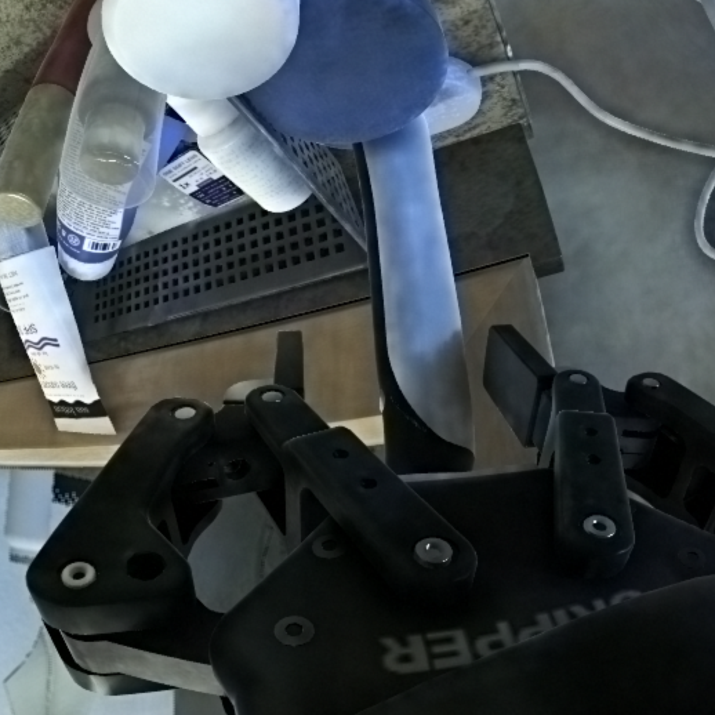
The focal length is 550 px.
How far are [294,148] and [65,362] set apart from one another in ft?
0.630

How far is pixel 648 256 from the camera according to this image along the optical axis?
23.1 cm

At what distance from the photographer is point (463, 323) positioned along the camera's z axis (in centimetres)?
24.1

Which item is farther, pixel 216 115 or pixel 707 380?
pixel 707 380

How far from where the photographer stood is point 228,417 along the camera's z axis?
0.119 metres

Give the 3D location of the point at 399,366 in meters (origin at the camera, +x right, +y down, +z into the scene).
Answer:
(0.013, 0.003, 0.165)

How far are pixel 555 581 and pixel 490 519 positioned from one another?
1.7cm

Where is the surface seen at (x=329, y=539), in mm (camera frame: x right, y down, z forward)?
(-4, 28, 83)

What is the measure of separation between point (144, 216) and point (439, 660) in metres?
0.311

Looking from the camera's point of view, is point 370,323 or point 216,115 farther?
point 370,323

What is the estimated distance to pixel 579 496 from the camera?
82mm

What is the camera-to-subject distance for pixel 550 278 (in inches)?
9.85

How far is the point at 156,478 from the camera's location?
0.090 meters

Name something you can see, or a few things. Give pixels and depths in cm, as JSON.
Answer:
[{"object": "gray organizer basket", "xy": [169, 214], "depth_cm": 31.2}]

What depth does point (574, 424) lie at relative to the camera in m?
0.101

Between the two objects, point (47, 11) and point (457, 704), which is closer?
point (457, 704)

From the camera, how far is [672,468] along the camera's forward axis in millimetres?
121

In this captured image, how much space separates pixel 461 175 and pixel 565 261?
0.068 meters
